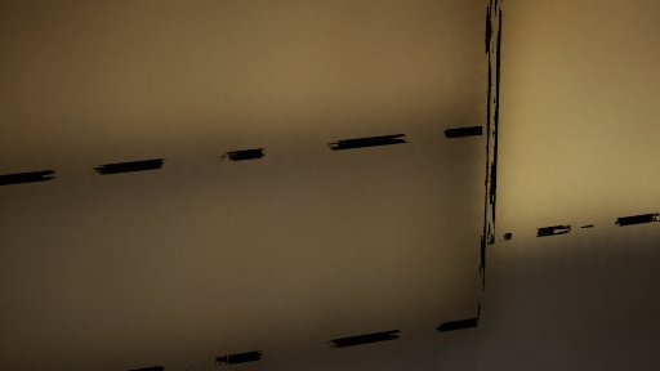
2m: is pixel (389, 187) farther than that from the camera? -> Yep.
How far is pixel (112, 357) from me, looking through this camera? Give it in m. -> 3.35m.
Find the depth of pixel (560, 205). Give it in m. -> 3.70m.
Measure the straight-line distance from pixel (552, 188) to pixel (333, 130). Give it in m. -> 0.41m.
